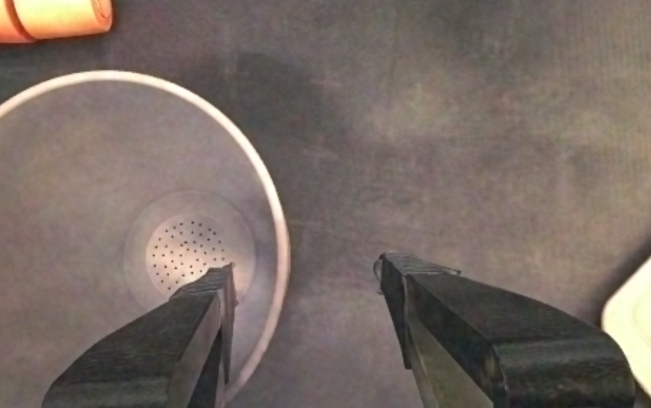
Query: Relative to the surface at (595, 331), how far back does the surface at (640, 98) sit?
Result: 18.4 centimeters.
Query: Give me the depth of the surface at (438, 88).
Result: 26.8 centimeters.
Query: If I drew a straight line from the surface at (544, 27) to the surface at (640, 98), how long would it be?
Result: 6.2 centimeters.
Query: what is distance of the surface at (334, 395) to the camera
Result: 25.0 centimeters.
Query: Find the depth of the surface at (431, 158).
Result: 26.4 centimeters.
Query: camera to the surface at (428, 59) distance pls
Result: 27.0 centimeters.
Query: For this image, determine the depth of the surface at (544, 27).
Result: 27.1 centimeters.
